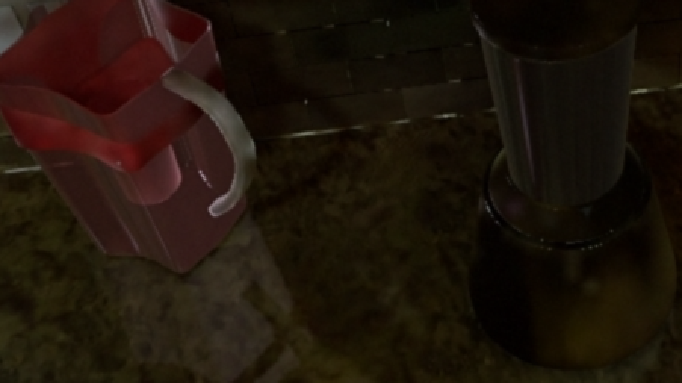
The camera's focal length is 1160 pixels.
The width of the red pitcher is about 19.4 cm.
In the depth comparison of the blender and the red pitcher, the closer one is the blender.
The straight-line distance between the blender seen at (x=564, y=82) and the red pitcher seen at (x=127, y=117) is 37.6 cm.
Judging from the image, the red pitcher is about 27.5 cm long.
